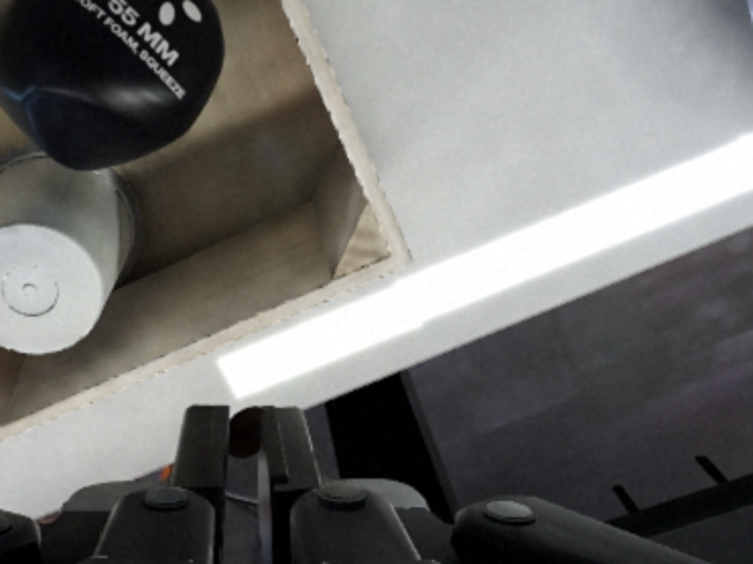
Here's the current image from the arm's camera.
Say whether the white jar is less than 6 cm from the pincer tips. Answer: no
